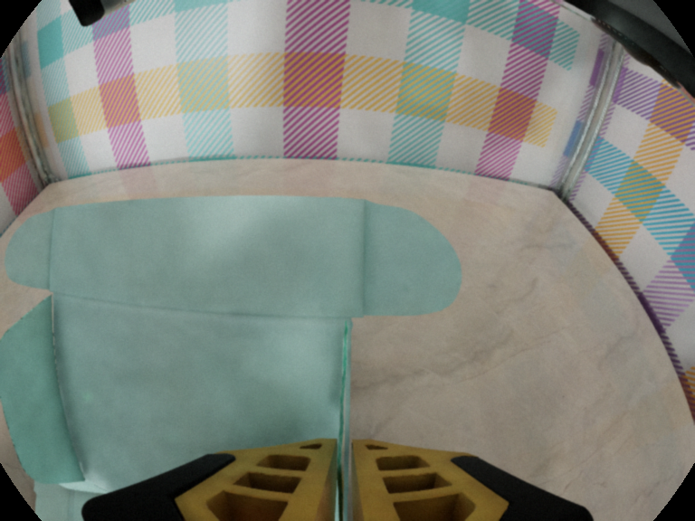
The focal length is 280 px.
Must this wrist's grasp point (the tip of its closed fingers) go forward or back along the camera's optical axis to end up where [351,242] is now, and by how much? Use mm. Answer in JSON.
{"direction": "forward", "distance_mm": 20}

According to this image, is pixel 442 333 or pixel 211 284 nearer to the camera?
pixel 211 284

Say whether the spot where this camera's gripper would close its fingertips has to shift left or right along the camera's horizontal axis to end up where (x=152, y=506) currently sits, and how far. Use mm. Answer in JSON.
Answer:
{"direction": "left", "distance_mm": 22}

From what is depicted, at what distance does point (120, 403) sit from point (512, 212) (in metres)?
0.468

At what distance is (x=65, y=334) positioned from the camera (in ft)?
0.242

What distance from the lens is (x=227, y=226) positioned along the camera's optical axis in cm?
8.7

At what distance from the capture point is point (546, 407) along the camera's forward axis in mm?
160

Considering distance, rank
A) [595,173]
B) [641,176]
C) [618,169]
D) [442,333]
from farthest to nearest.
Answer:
[595,173]
[618,169]
[641,176]
[442,333]

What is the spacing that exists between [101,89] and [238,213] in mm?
525

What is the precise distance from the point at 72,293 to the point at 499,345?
0.931ft

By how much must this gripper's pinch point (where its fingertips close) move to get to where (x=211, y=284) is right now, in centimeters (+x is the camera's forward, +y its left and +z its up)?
(1.4, 4.4, 5.1)

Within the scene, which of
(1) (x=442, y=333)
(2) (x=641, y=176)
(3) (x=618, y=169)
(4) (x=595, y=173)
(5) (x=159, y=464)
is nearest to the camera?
(5) (x=159, y=464)

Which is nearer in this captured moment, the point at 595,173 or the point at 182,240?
the point at 182,240

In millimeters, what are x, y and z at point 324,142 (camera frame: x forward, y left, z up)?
(422, 38, 192)

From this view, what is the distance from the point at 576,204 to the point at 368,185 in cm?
49.8

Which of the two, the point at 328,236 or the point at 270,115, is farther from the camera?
the point at 270,115

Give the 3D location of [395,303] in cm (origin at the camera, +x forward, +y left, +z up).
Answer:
(8.6, -1.5, -1.4)

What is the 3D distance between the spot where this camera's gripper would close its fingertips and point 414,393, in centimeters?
11.6

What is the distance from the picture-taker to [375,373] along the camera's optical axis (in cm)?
18.1

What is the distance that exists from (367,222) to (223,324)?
59mm

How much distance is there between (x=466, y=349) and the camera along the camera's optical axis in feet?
0.652

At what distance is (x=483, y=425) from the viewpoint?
6.06 inches

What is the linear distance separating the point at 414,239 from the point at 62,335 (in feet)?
0.506

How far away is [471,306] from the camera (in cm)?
23.1

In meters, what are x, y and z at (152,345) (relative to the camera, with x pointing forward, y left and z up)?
(0.080, 0.071, -0.031)

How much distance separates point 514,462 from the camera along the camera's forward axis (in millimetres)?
131

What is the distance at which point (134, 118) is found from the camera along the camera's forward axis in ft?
1.107
